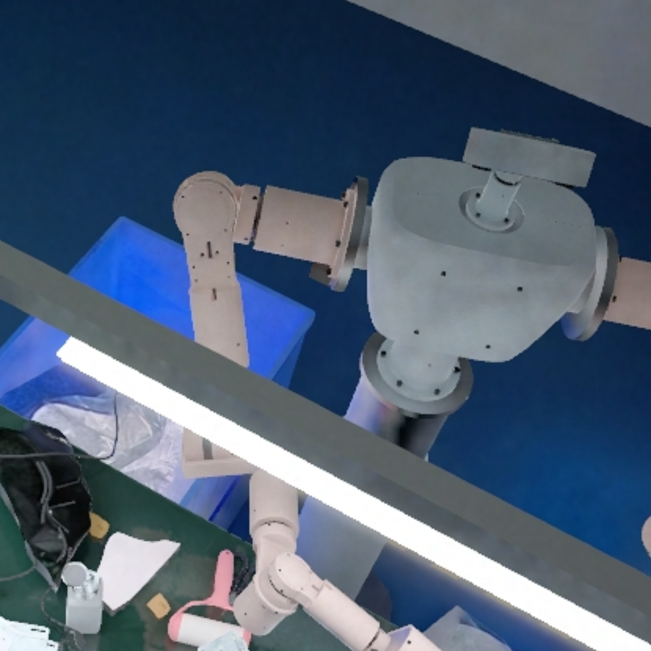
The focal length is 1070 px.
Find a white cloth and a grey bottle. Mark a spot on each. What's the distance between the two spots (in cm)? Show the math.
White cloth: at (137, 562), depth: about 180.5 cm
Grey bottle: at (83, 600), depth: about 163.8 cm
Difference in the image plane: about 7.5 cm
Depth difference = 180.5 - 163.8 = 16.7 cm
Straight-line distance = sqrt(difference in the image plane^2 + depth difference^2) = sqrt(7.5^2 + 16.7^2) = 18.3 cm
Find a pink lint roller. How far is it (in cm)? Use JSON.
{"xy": [184, 632], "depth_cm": 170.0}
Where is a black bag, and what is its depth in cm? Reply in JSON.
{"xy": [55, 493], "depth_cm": 179.9}
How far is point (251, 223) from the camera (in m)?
1.507
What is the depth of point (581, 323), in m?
1.515
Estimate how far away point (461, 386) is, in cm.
173.2
